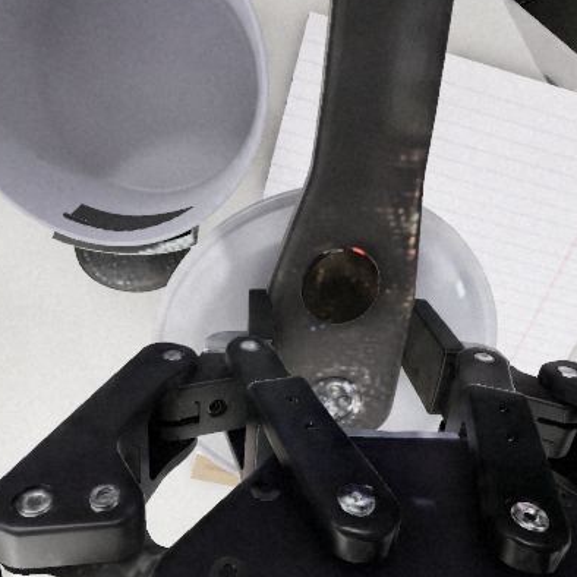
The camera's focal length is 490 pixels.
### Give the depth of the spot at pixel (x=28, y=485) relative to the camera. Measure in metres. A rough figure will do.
0.07

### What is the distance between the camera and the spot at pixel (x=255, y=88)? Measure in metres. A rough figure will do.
0.26

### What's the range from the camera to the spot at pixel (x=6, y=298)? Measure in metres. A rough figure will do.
0.29

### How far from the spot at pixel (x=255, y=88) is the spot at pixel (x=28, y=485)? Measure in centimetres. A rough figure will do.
23

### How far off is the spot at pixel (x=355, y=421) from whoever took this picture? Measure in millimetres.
174

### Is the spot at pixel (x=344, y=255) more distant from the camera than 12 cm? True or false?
True

